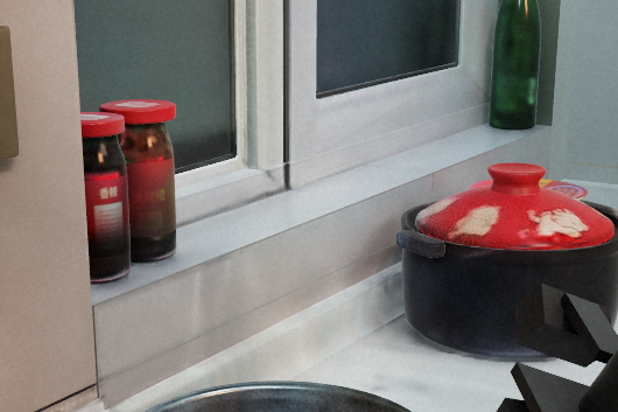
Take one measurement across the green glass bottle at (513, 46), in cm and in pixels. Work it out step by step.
Real size ≈ 6.7 cm
Endpoints: (493, 46), (541, 48)
Apparent size = √((541 − 493)² + (48 − 46)²) = 48 px
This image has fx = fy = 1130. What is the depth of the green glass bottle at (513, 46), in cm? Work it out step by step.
Distance from the camera = focal length × real size ÷ apparent size = 1130 × 6.7 ÷ 48 = 157.7 cm
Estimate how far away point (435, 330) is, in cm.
117.4
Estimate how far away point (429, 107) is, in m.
1.540
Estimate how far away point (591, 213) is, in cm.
117.9
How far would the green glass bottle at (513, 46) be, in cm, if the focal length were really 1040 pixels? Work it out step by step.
Distance from the camera = focal length × real size ÷ apparent size = 1040 × 6.7 ÷ 48 = 145.2 cm
